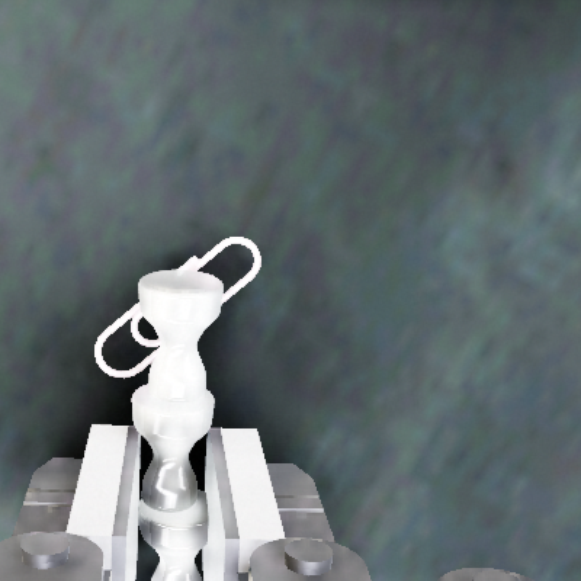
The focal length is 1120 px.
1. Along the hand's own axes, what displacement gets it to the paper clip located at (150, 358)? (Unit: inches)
0.1 inches left, 0.8 inches up, 0.3 inches forward
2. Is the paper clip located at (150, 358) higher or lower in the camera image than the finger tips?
higher
